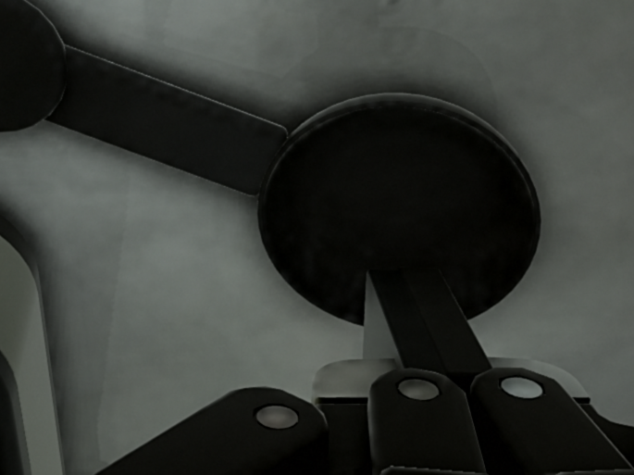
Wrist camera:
**How far away is the spot at (x=597, y=254) from the hand's fingertips?**
Roughly 0.067 metres.

**Compute the lateral displacement of the black coffee scoop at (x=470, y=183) from the center of the fingertips.**
0.019 metres right.

**Relative to where the hand is now, is the spot at (x=602, y=46) left or right?**
Right.

**Along the direction of approach, how far does the black coffee scoop lie ahead of the tips?**
Roughly 0.030 metres.

**Relative to the claw's center line in the wrist camera, how far up or down is the black coffee scoop?**
0.015 metres up.

